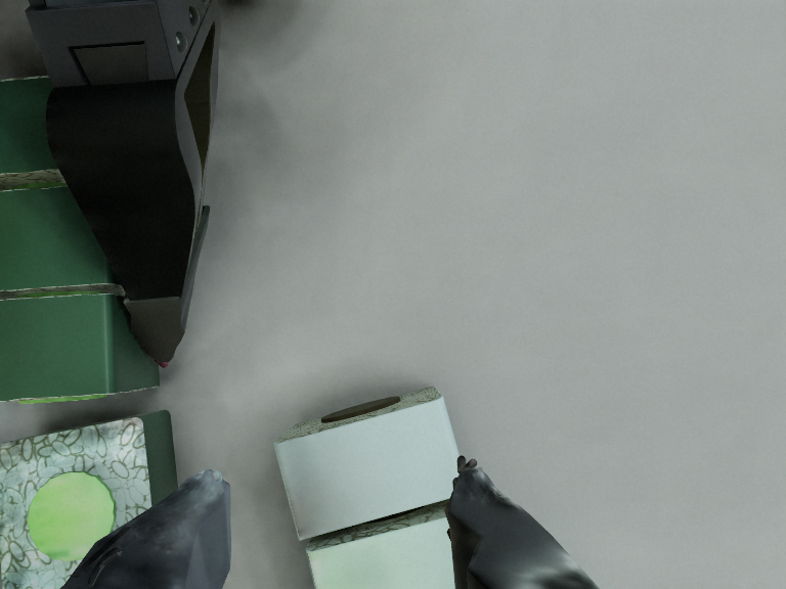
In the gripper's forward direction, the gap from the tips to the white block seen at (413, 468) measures 3.0 cm.
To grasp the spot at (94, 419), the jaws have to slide left.
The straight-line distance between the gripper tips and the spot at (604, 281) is 10.9 cm.
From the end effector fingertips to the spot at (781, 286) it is 13.9 cm.
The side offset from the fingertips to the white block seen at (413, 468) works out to 1.2 cm right.
